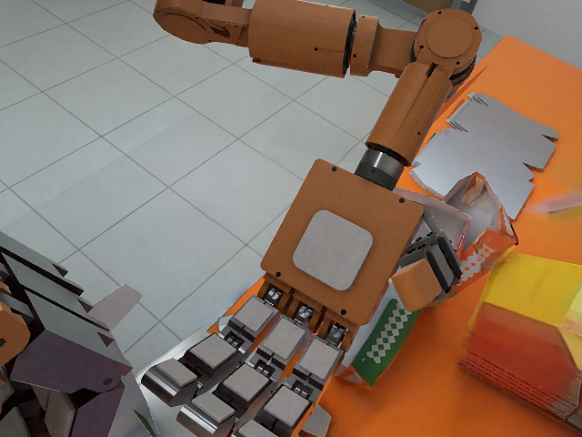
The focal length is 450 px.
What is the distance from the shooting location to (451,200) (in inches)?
22.71

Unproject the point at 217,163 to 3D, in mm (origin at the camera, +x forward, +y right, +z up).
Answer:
(1896, -307, 231)

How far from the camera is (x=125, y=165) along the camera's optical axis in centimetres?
182.9

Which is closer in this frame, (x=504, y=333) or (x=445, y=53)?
(x=445, y=53)

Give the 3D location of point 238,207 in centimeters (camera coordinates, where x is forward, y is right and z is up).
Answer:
(176.6, -20.4, 4.5)

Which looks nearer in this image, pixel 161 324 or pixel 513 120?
pixel 513 120

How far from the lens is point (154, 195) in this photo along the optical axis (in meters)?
1.753

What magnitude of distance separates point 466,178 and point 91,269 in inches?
52.87

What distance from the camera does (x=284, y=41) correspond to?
477 mm

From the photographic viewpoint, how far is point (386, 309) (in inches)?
19.74

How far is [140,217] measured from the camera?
5.522 ft

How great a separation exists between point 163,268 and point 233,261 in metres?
0.240

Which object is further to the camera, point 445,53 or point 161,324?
point 161,324

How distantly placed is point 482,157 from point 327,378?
559mm

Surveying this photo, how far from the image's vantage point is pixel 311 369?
39.6cm

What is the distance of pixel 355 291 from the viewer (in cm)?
40.9

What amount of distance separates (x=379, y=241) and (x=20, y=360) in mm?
293
